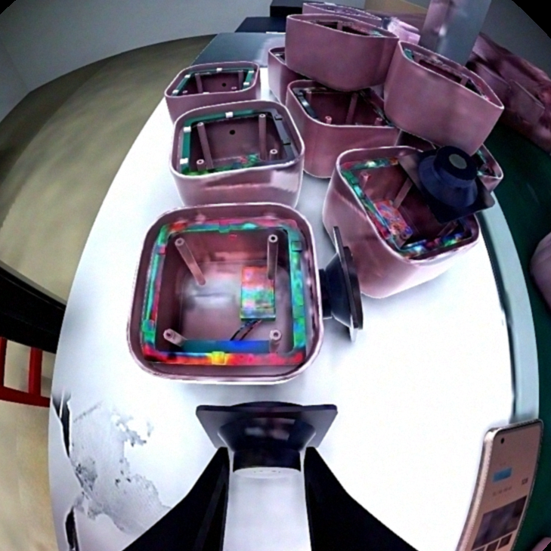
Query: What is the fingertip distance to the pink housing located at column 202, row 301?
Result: 10.1 centimeters.
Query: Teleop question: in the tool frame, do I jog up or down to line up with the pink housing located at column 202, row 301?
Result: Up.
